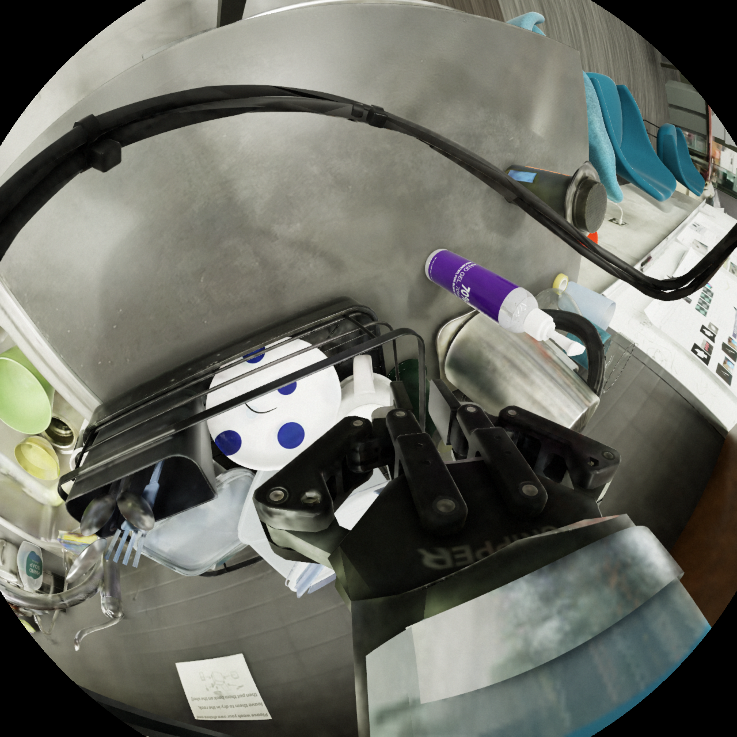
The distance between the lens and the black dish rack located at 352,335 is 36.2 cm.
Measured from the camera, the purple bottle located at 493,298 is 27.2 cm away.
Behind the spot at pixel 212,177, at a greater camera distance, sits the spot at pixel 538,186, by 8.1 cm.
From where the picture was taken, the spot at pixel 361,430 is about 11.2 cm away.
Depth-wise, of the spot at pixel 572,462 and the spot at pixel 120,466, the nearer is the spot at pixel 572,462.
